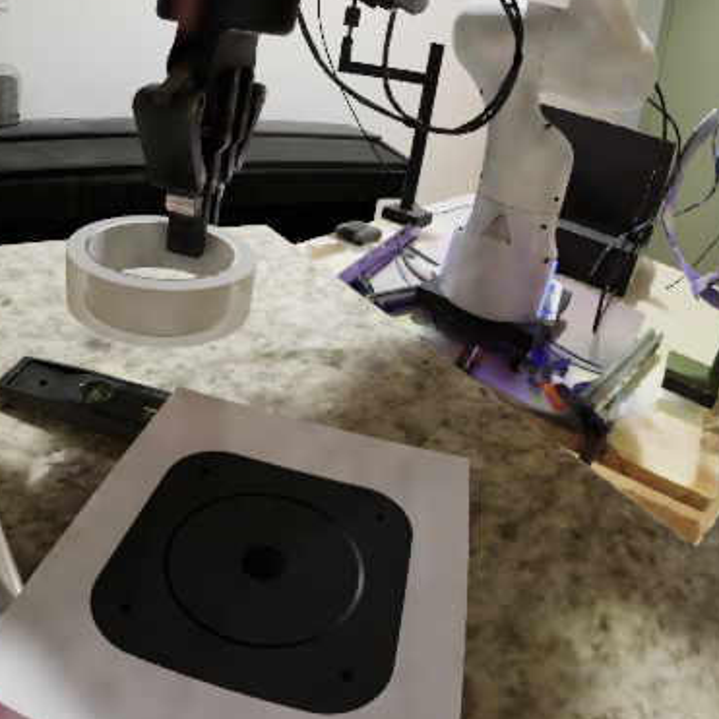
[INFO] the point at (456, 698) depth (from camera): 5.7 in
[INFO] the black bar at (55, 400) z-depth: 11.6 in
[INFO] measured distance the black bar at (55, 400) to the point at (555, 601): 11.5 in
